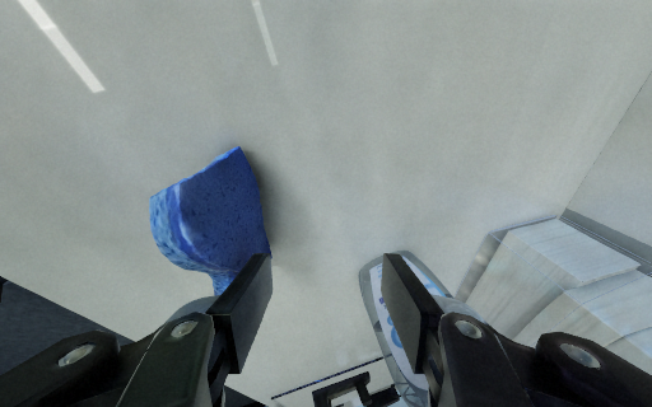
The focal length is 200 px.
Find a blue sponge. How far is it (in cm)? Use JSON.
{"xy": [223, 235], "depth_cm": 10.7}
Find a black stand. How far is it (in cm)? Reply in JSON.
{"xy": [340, 388], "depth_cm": 44.9}
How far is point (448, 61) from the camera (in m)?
0.139
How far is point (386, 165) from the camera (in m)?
0.175
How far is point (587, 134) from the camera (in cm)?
20.8
